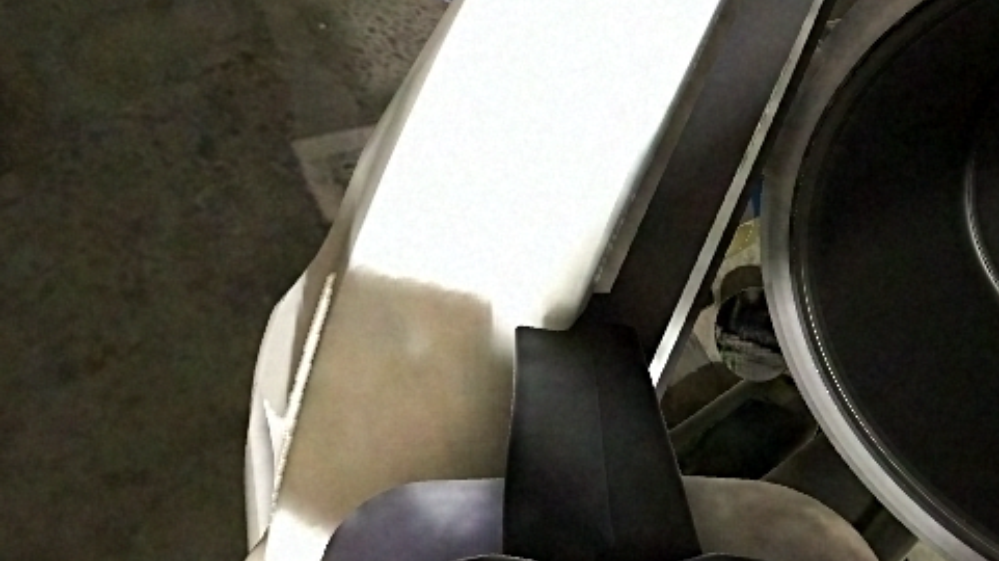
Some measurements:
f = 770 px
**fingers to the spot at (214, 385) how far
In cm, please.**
43.2 centimeters

